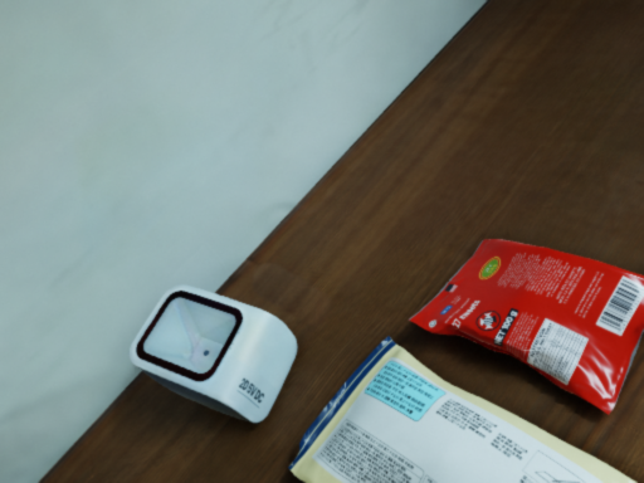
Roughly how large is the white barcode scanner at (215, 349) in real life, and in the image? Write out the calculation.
Actual size ≈ 13.9 cm
Endpoints: (145, 320), (285, 379)
Apparent size = √((285 - 145)² + (379 - 320)²) = 152 px
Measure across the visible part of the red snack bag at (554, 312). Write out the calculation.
Actual size ≈ 15.0 cm
Endpoints: (460, 268), (636, 350)
Apparent size = √((636 - 460)² + (350 - 268)²) = 194 px
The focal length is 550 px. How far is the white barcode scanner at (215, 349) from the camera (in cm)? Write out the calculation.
Distance = focal length × actual size / apparent size = 550 × 13.9 / 152 = 50.3 cm
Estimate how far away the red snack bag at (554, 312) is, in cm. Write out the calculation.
Distance = focal length × actual size / apparent size = 550 × 15.0 / 194 = 42.5 cm
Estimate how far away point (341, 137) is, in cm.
68.9
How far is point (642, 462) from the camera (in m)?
0.336
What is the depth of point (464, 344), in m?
0.444
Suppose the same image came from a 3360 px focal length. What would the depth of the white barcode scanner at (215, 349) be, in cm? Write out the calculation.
Distance = focal length × actual size / apparent size = 3360 × 13.9 / 152 = 307.3 cm
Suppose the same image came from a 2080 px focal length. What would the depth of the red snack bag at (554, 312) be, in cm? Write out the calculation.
Distance = focal length × actual size / apparent size = 2080 × 15.0 / 194 = 160.8 cm
